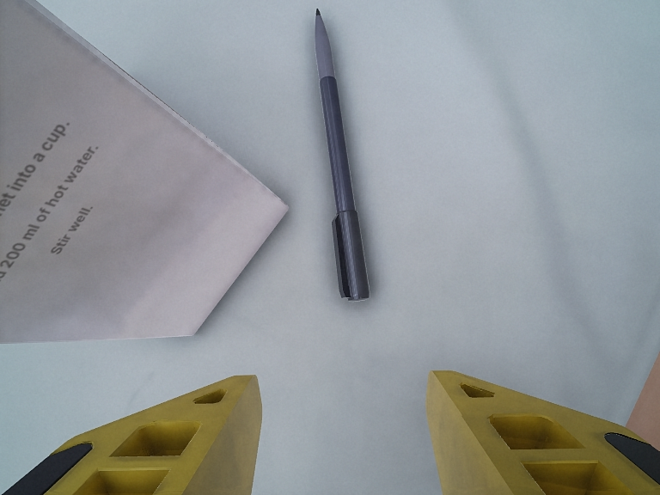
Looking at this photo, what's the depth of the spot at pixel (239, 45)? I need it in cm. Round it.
21 cm

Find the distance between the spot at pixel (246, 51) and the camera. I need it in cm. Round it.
21 cm

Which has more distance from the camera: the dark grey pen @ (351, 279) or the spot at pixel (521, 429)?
the dark grey pen @ (351, 279)

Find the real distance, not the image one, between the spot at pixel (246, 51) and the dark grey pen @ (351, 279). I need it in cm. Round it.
14 cm

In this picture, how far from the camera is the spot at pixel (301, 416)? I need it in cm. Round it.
18 cm

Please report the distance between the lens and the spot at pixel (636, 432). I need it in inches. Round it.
6 in

